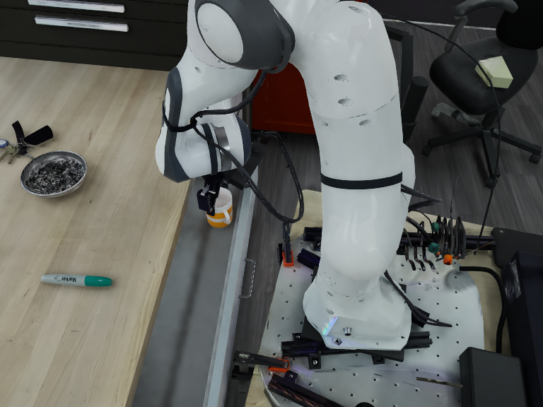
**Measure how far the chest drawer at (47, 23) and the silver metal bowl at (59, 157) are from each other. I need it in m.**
0.462

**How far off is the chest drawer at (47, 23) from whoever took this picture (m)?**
1.281

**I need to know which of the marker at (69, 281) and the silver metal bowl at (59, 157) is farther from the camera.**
silver metal bowl

